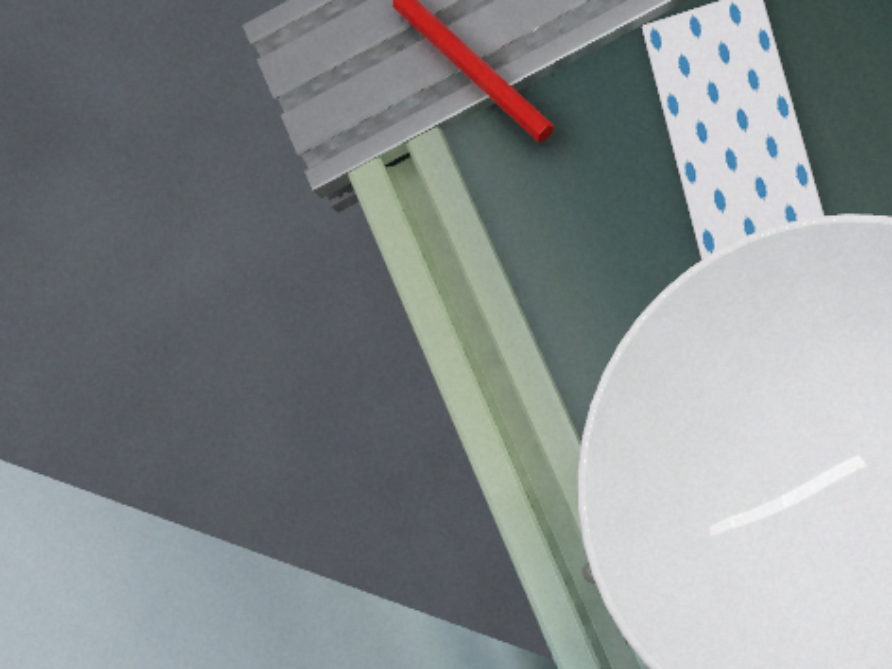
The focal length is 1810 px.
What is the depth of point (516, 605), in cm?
150.4
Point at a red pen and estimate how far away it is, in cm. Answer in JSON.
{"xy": [486, 84], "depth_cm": 76.1}
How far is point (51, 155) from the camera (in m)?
1.71
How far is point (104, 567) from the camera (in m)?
0.41
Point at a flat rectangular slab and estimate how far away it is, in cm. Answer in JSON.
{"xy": [737, 51], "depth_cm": 75.3}
